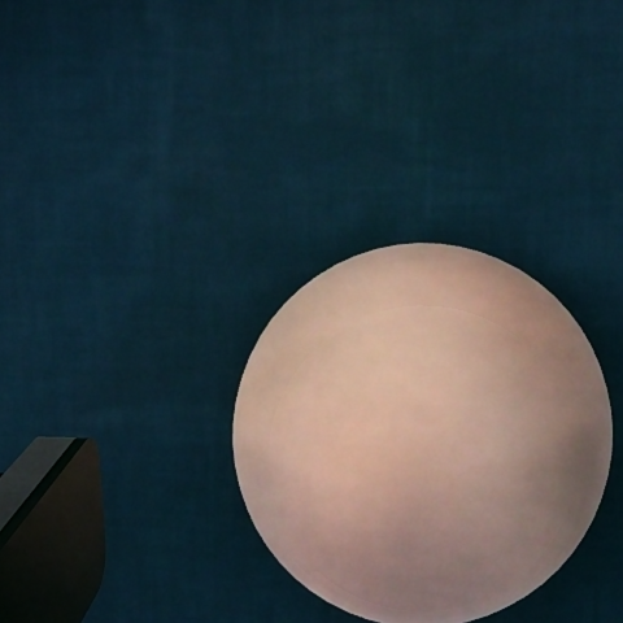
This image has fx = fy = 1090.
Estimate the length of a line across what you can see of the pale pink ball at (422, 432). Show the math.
Actual size ~ 5.7 cm
Opposite edges: (233, 432), (612, 432)
Size in pixels = 612 - 233 = 379 px
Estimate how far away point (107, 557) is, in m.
0.209
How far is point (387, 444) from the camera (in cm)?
14.8
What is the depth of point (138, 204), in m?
0.204
